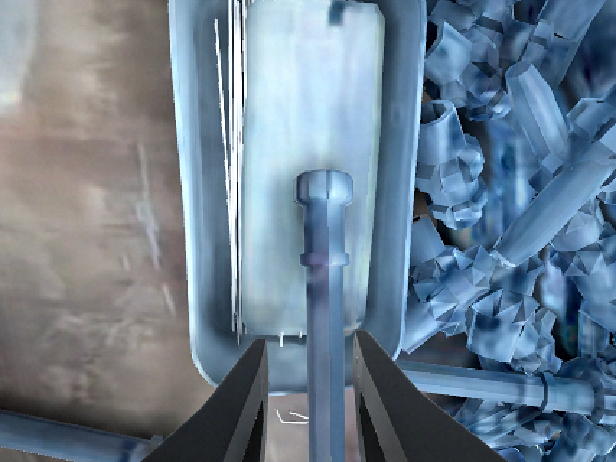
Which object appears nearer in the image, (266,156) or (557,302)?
(266,156)

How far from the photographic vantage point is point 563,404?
158mm

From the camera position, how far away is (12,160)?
143 mm

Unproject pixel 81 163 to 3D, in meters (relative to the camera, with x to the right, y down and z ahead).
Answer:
(-0.071, -0.021, 0.146)

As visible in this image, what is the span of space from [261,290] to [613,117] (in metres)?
0.11

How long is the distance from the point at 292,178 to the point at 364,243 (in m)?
0.03

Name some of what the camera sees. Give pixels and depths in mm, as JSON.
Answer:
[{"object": "blue-grey stem", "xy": [323, 345], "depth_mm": 124}]

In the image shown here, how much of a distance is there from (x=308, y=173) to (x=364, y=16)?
4.7 centimetres

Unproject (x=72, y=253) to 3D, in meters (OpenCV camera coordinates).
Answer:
(-0.077, 0.007, 0.152)

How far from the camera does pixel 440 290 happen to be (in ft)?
0.47

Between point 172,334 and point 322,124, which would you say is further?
point 172,334

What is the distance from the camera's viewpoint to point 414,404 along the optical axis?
0.07 m

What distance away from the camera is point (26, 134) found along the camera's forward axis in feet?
0.47

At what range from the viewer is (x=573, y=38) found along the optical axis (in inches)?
5.24

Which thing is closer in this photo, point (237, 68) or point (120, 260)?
point (237, 68)

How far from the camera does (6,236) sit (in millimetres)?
148

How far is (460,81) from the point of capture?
12.8 centimetres

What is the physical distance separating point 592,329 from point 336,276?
4.43 inches
